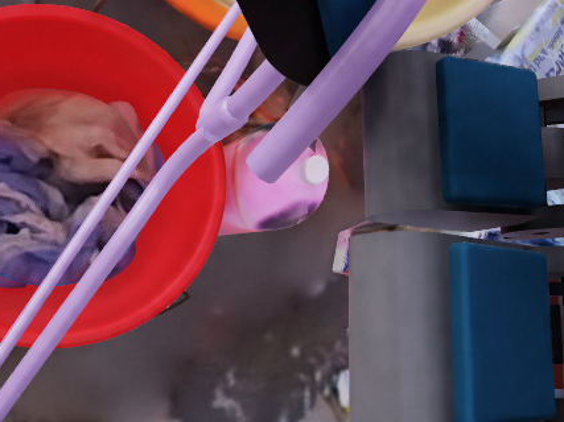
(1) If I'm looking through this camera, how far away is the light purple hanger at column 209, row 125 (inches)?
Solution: 6.5in.
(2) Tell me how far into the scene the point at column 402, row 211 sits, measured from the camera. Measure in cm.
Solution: 9.7cm.
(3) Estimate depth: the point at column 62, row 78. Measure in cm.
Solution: 80.2cm.
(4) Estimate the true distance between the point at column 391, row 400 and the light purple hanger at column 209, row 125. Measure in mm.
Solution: 101mm.
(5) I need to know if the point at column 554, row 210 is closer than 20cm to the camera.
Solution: Yes.
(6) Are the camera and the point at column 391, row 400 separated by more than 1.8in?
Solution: Yes.
